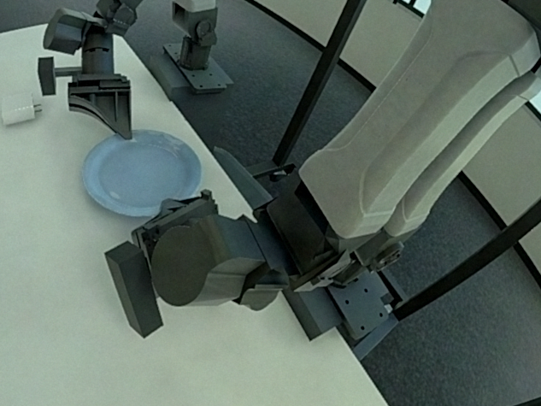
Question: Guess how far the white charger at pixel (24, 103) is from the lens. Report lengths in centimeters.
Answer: 44.3

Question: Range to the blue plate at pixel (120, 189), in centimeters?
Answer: 41.9

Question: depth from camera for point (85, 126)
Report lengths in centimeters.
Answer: 49.6

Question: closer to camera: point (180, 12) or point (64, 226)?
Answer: point (64, 226)

